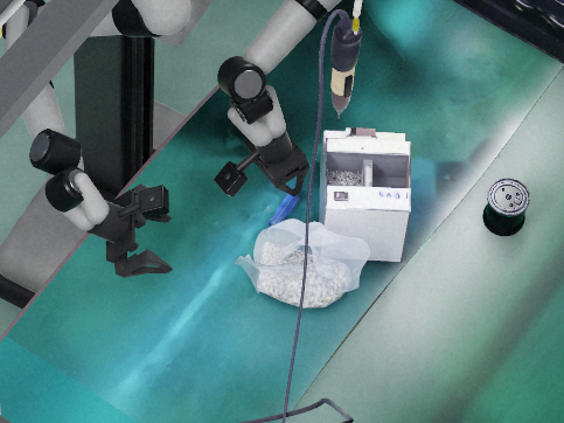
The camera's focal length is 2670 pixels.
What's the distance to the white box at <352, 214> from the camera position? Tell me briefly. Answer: Roughly 4.30m from the viewpoint.
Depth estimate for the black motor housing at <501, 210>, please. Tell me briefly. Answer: 4.41m, roughly.
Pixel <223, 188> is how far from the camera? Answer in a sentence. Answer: The depth is 4.33m.
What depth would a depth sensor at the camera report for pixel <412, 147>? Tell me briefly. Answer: Around 4.54m.
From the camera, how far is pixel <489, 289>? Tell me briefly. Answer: Around 4.41m.
